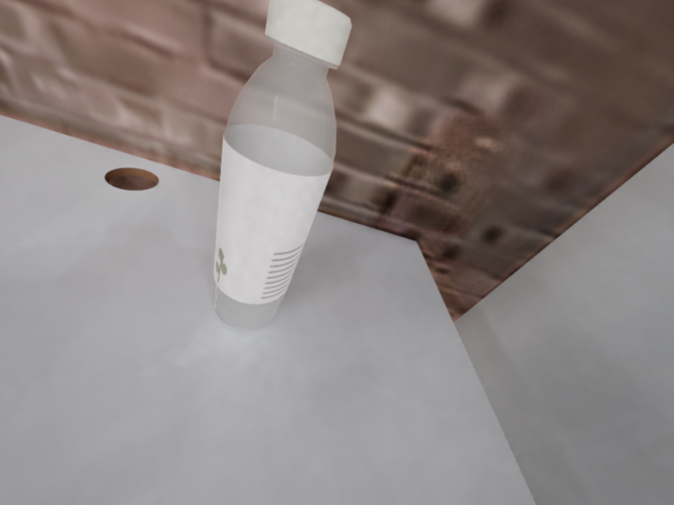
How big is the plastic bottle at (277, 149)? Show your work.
Actual size ~ 19.8 cm
Edges: (216, 312), (313, 56)
Size in the image = sqrt((313 - 216)**2 + (312 - 56)**2) = 274 px
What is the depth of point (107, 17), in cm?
29.7
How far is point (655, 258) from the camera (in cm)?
33.3
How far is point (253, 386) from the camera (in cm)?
20.4
